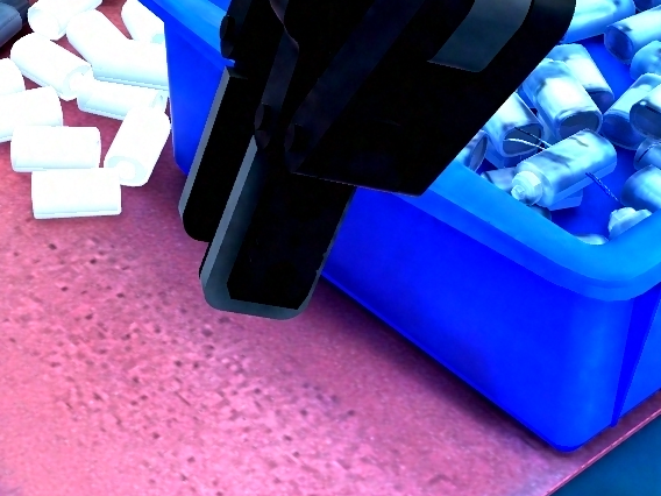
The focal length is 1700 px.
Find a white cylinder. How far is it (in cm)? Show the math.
Location: (105, 186)
Endpoints: (31, 195), (120, 190)
Size in the image = √((120 − 31)² + (195 − 190)²) = 89 px
Real size ≈ 2.5 cm
Distance from the camera = focal length × real size / size in the image = 1700 × 2.5 / 89 = 47.8 cm
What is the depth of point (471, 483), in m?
0.409
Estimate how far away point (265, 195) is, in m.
0.320
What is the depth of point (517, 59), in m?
0.266
